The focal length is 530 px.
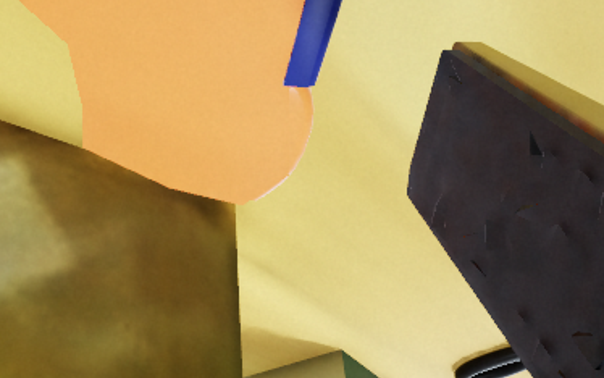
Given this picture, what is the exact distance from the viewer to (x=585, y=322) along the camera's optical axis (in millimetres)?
52

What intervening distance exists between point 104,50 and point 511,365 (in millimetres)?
361

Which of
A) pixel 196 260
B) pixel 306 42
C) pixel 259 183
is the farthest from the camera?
pixel 196 260

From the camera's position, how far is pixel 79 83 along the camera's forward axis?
81mm

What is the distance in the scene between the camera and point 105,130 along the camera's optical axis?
0.090m

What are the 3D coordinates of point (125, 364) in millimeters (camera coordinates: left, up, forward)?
(48, -48, 141)

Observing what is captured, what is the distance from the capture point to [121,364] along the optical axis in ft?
0.459

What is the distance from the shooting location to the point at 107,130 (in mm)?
90

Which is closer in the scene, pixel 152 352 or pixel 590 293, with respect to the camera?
pixel 590 293

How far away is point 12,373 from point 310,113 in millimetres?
95

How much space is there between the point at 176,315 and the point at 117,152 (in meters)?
0.079

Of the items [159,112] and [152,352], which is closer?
[159,112]

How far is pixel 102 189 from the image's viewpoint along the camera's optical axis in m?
0.165

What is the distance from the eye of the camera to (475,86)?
69 mm

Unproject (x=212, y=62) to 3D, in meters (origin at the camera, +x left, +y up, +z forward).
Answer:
(0.014, 0.020, 0.083)

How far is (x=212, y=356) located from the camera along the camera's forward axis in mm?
160

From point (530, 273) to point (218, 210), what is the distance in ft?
0.477

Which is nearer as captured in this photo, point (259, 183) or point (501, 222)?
point (501, 222)

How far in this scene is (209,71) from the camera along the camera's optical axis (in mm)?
84

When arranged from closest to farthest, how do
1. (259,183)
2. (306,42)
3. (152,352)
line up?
1. (306,42)
2. (259,183)
3. (152,352)

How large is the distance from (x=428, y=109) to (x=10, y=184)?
12.1cm

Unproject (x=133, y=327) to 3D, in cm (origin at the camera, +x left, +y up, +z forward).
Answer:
(4.8, -4.0, 14.8)
